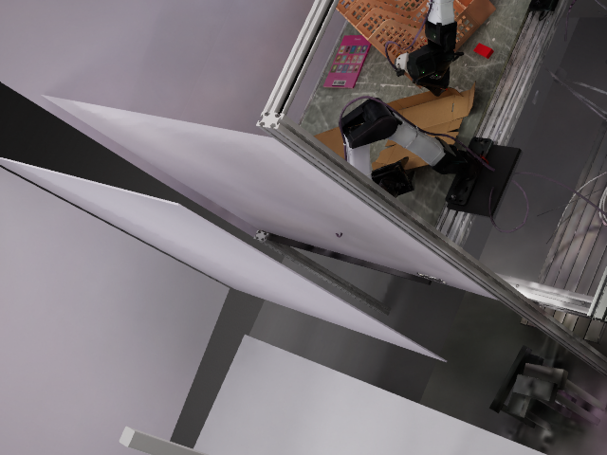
Say the depth of the pink picture booklet at (343, 80). Use m. No need to be exact. Return JSON.
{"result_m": 3.1}
Let me know the depth of the spot at (502, 15). Use m. No need to be exact. Return JSON.
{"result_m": 2.7}
Depth-wise, the spot at (454, 397) or the spot at (413, 35): which comes first? Return JSON.
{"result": "spot at (413, 35)"}
Determine whether the spot at (299, 246) is positioned farther from the camera than the spot at (298, 139). Return JSON.
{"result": true}
camera to the spot at (488, 212) distance pls
Use m. No need to be exact. Return JSON.
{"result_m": 2.5}
Please estimate how far the spot at (454, 397) lies from the pink picture booklet at (343, 80). Use m. No need to be exact. Return JSON.
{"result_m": 1.1}
Tell me the distance from the viewpoint to the spot at (354, 31). Use m. No need to be exact. Return JSON.
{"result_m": 3.1}
Distance between the spot at (354, 31) and the spot at (298, 139) please
Use m. No need to be exact. Return JSON.
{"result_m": 1.6}
